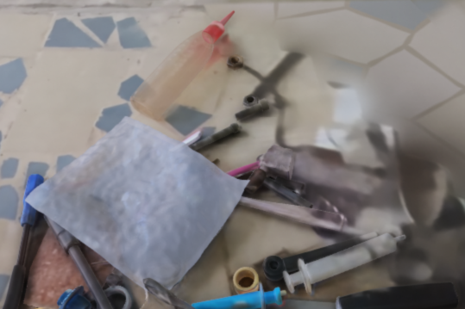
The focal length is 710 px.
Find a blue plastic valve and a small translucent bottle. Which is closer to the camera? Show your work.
Blue plastic valve: at (73, 302), depth: about 55.8 cm
Small translucent bottle: at (155, 100), depth: about 69.7 cm
Comparison: 55.8 < 69.7
Closer to the camera: blue plastic valve
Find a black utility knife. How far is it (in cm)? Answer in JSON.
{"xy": [406, 295], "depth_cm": 52.4}
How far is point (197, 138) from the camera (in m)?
0.669
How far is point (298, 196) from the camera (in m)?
0.609
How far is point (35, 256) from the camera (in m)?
0.619
